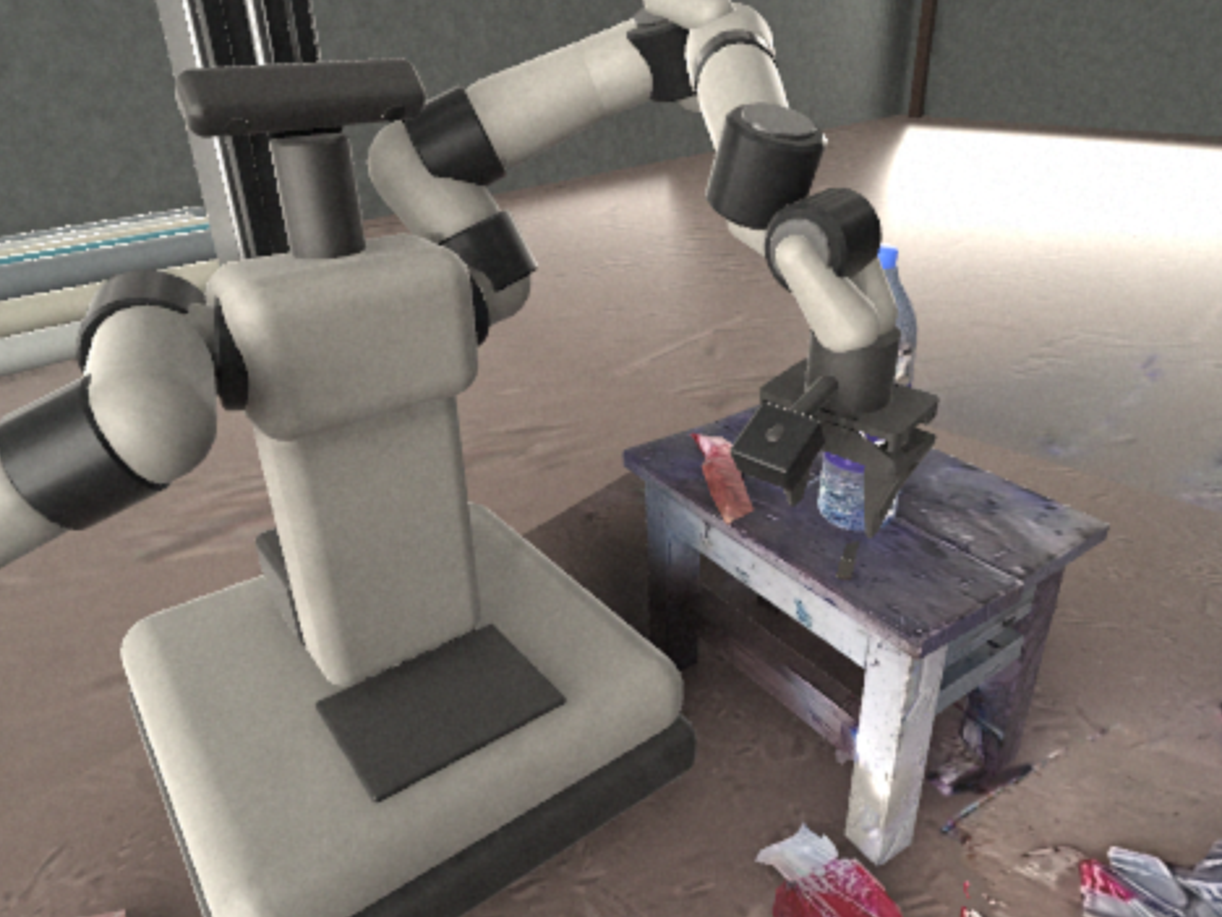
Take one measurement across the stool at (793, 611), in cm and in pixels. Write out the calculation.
True span ≈ 46.5 cm
Endpoints: (647, 552), (1028, 706)
Apparent span = √((1028 − 647)² + (706 − 552)²) = 411 px
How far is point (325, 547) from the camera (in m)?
0.765
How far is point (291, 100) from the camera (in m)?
0.627
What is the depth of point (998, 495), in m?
0.923
